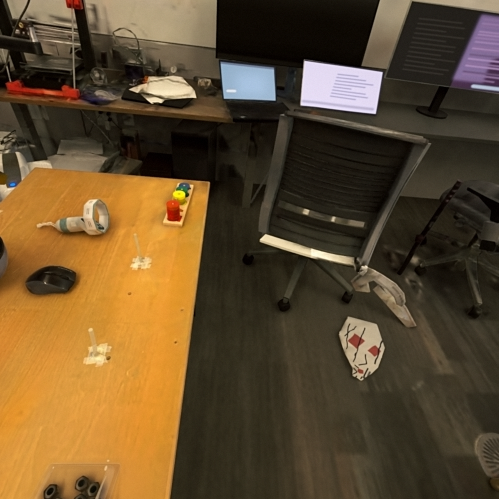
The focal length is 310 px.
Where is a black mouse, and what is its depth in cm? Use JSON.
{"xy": [57, 276], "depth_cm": 69.1}
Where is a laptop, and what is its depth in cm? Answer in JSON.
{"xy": [260, 106], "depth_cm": 167.1}
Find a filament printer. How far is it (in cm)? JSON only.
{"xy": [64, 76], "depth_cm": 152.8}
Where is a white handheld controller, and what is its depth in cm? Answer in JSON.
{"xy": [76, 223], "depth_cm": 81.9}
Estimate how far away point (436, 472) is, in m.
1.17
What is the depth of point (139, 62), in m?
1.75
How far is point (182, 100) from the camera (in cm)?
164.7
